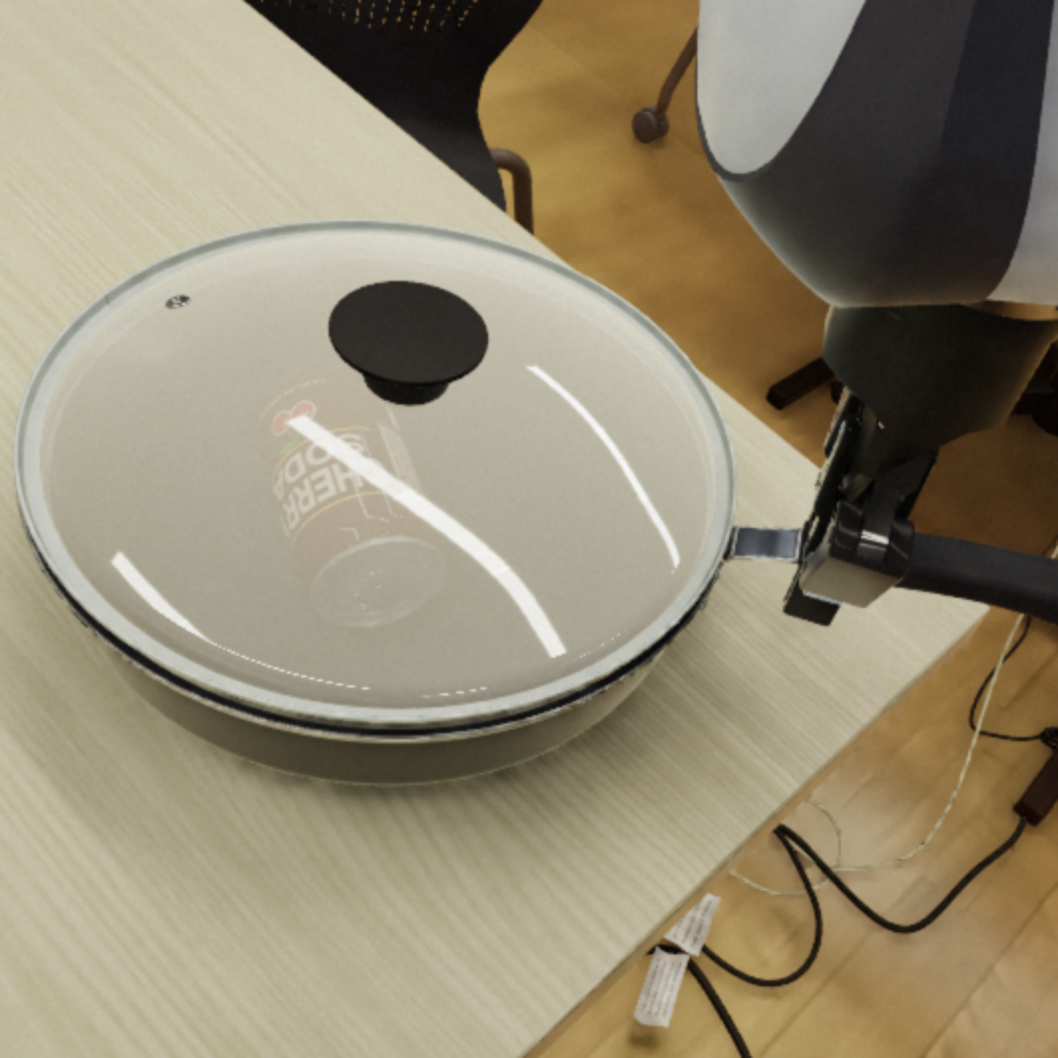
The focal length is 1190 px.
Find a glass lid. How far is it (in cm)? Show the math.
Pixel: (226, 465)
Endpoints: (14, 474), (736, 474)
Apparent size = 736 − 14 = 722 px
Actual size ≈ 27.2 cm
Depth = focal length × actual size / apparent size = 1190 × 27.2 / 722 = 44.8 cm
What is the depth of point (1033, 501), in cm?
176.8
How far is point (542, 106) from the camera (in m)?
2.103
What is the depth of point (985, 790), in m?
1.411
